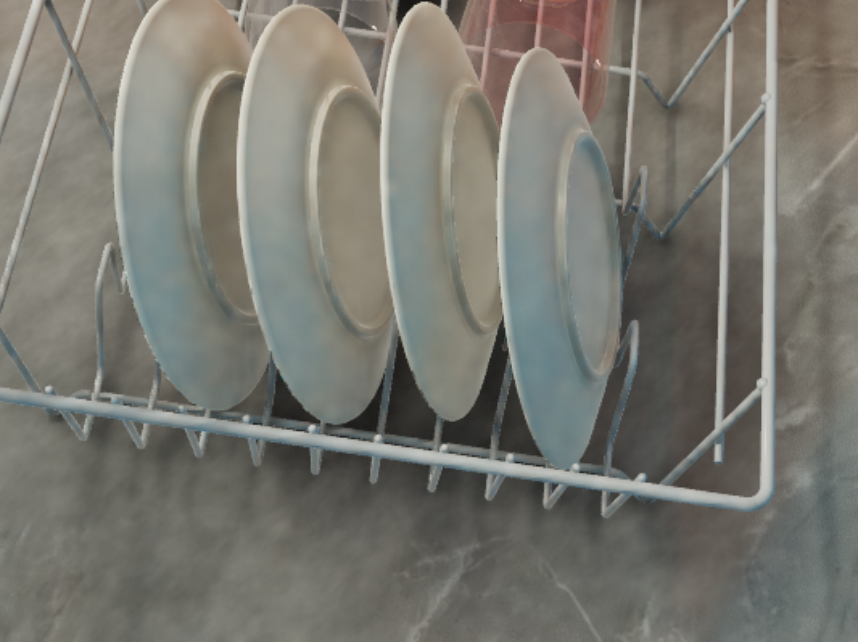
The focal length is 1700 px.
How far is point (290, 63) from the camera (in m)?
0.688
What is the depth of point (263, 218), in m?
0.657
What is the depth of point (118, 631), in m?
0.716
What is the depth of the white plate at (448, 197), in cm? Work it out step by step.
Physical span ~ 17.7 cm
Edge pixels: (438, 6), (442, 418)
Span in the image = sqrt((442 - 438)**2 + (418 - 6)**2) = 412 px
Depth = focal length * physical span / span in the image = 1700 * 17.7 / 412 = 73.0 cm
